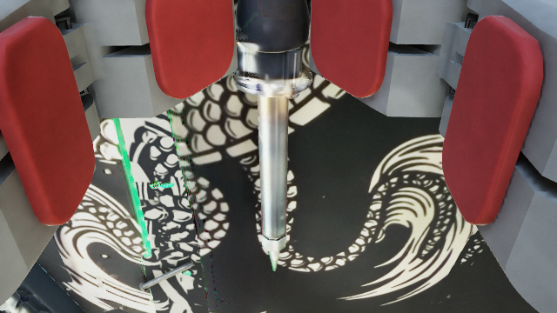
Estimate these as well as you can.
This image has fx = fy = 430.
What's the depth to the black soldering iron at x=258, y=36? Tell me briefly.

In this image, the depth of the black soldering iron at x=258, y=36 is roughly 125 mm.

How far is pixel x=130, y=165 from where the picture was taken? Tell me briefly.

The range from the camera to pixel x=130, y=165 is 185 mm.

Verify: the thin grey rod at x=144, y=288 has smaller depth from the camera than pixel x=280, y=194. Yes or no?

no

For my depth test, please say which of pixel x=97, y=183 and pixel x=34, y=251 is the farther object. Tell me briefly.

Comparing how far pixel x=97, y=183 and pixel x=34, y=251 are from the camera, the farther is pixel x=97, y=183.

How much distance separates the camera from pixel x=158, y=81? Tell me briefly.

The distance from the camera to pixel x=158, y=81 is 103 mm.

